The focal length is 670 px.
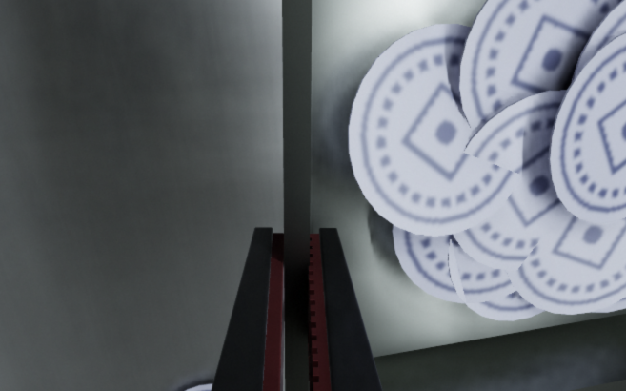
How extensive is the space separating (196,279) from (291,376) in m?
0.144

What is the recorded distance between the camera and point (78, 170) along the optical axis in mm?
264

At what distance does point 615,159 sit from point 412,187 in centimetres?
5.6

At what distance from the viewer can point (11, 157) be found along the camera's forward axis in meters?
0.253

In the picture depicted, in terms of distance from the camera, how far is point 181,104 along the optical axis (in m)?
0.265

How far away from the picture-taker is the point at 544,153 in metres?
0.175

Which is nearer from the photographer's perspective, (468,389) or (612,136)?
(612,136)

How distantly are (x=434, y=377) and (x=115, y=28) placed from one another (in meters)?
0.163

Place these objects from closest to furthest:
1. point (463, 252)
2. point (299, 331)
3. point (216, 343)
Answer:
point (299, 331), point (463, 252), point (216, 343)

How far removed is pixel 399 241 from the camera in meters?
0.179

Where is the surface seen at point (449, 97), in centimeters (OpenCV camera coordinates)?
(3.3, -2.4, 16.4)

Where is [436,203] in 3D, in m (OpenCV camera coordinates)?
(0.031, 0.002, 0.169)

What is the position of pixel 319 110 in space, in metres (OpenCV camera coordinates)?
(0.002, -0.021, 0.168)

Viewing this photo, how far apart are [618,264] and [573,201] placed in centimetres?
3.4

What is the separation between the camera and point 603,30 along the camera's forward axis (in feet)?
0.535

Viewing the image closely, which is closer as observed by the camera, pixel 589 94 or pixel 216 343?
pixel 589 94

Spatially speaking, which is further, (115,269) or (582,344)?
(115,269)

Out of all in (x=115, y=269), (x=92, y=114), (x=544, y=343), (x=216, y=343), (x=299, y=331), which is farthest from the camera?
(x=216, y=343)

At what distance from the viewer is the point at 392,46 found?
0.157 meters

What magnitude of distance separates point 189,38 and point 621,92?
6.05 inches

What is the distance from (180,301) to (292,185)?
0.578 feet

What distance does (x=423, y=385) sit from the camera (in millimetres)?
196

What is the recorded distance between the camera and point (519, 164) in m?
0.174
